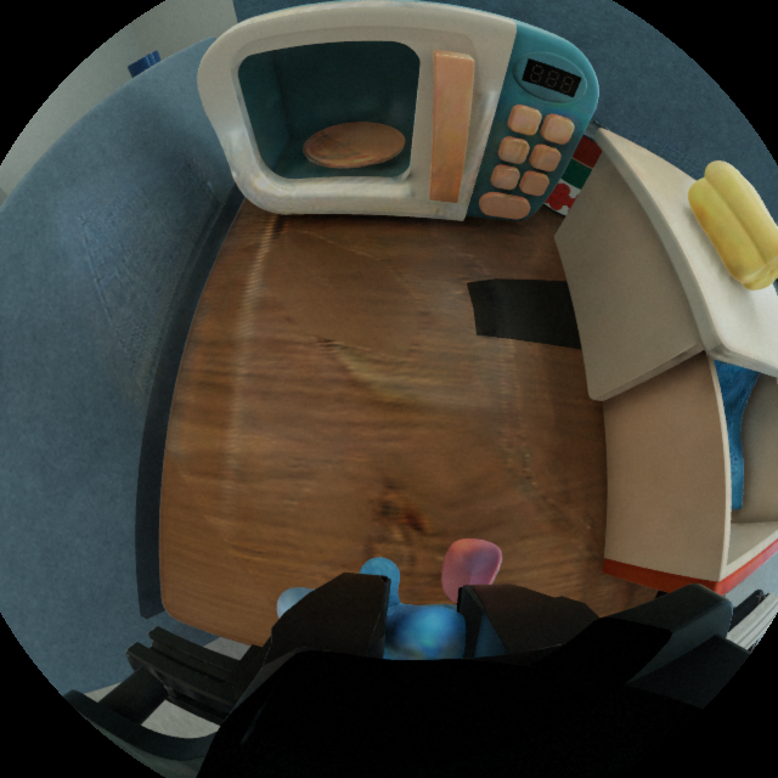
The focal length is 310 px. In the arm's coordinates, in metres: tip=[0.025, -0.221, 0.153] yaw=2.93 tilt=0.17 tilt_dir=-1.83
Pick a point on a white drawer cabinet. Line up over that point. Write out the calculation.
White drawer cabinet: at (636, 331)
Spot straight below the gripper: (404, 550)
Offset right in the image ≈ 0.114 m
Offset up in the image ≈ 0.096 m
Image right, in the arm's axes = (cos(yaw), sin(yaw)) = (cos(2.93), sin(2.93)) = (-0.978, 0.210)
Image up, in the arm's axes = (-sin(yaw), cos(yaw)) = (-0.210, -0.978)
Move = offset right × image right + offset up × image up = 0.114 × (-0.978, 0.210) + 0.096 × (-0.210, -0.978) = (-0.132, -0.070) m
New position = tip + move = (0.025, -0.221) + (-0.132, -0.070) = (-0.107, -0.291) m
Length of the move = √((-0.132)² + (-0.070)²) = 0.149 m
Lined up already (within 0.02 m)? 0.149 ≥ 0.02, so no
